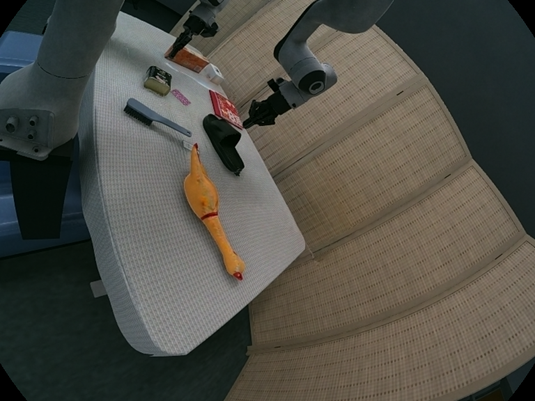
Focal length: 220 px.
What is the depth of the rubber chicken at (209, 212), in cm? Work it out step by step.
True size ≈ 27.5 cm
Edge pixels: (190, 166), (237, 278)
Size in the image = √((237 − 190)² + (278 − 166)²) = 121 px
Depth = focal length × true size / size in the image = 220 × 27.5 / 121 = 50.0 cm
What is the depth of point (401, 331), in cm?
66.1
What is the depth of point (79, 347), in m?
0.490
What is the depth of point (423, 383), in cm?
37.8
